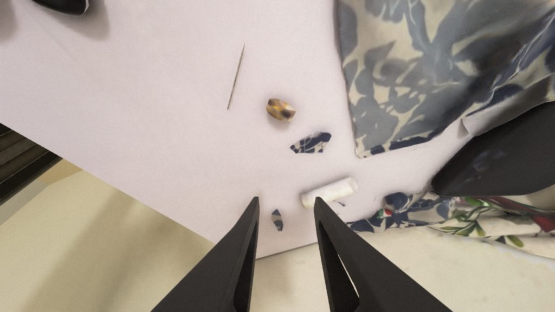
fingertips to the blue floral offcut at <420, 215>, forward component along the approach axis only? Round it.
~0.05 metres

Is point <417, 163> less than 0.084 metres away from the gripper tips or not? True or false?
false

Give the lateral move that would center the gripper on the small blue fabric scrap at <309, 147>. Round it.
right: 0.02 metres

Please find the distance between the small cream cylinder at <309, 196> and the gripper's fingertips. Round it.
~0.06 metres

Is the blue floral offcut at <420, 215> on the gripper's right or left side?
right

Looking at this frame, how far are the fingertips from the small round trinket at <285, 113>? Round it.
~0.06 metres

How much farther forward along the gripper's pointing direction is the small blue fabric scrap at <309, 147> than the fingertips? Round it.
~0.04 metres

